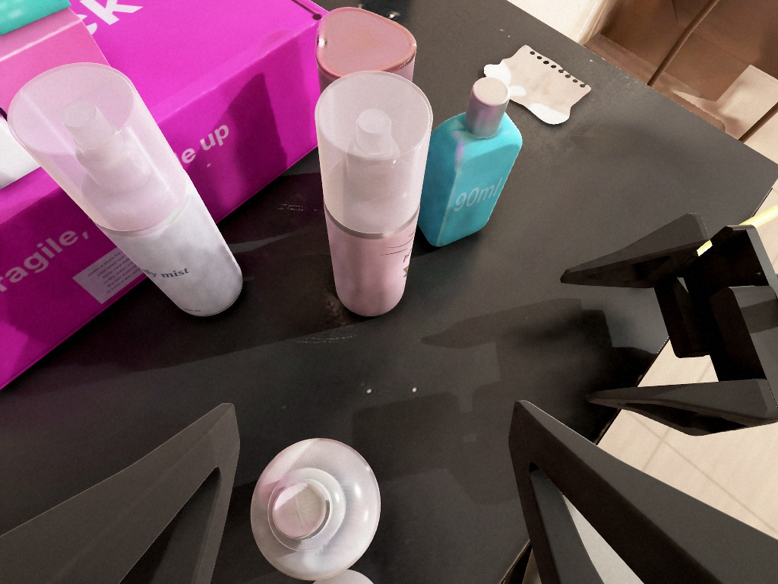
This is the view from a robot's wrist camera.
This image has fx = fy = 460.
### Is the torn note paper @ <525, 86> inside 80 cm of the manipulator's finger tips? True or false?
True.

### Determine how far the end effector tips are from the white spray bottle @ <185, 242>. Use centimetres. Just the number.
18.3

### Forward gap along the approach axis between gripper tips and point <418, 471>? Use centimetres. Just the number.
12.7

### In the picture from the camera on the wrist, what's the up/down difference between point <418, 471> and the gripper's direction line? Use centimetres.
down: 15.9

### What direction, left or right, puts the gripper in line with point <551, 183>?
right

### Along the line the hand is pointing, how far ahead of the fingertips does point <551, 183> lie? Use centimetres. Just the number.
30.4

### How far does point <144, 285> sit from the gripper fingertips? Use centimetres. Just the number.
29.2

### I need to center on point <418, 471>. Shift left or right?
right

